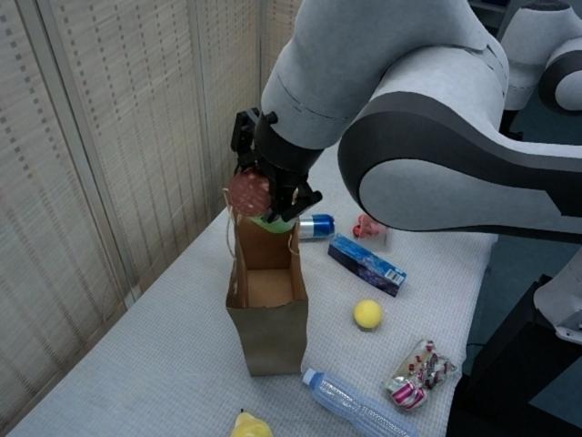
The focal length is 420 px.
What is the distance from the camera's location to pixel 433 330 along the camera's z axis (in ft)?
3.261

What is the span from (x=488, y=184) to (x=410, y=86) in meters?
0.079

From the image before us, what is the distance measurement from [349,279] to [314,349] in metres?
0.218

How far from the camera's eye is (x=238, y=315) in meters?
0.695

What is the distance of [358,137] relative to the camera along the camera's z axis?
269mm

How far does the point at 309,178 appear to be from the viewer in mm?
1360

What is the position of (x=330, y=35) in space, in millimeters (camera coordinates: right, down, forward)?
(28, -129, 300)

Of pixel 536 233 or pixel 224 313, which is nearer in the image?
pixel 536 233

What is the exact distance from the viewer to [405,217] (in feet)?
0.903

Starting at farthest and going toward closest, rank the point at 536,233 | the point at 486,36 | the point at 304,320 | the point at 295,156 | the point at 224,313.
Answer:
the point at 224,313, the point at 304,320, the point at 295,156, the point at 486,36, the point at 536,233

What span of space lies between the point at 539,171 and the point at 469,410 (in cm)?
145.9

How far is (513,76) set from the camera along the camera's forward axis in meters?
0.754

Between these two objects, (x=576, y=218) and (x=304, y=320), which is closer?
(x=576, y=218)

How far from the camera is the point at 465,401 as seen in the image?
1.462 metres

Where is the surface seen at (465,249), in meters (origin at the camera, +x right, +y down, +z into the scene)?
(0.486, 0.088, 1.185)

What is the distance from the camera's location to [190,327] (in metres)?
0.961

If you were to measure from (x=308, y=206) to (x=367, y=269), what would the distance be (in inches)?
25.19
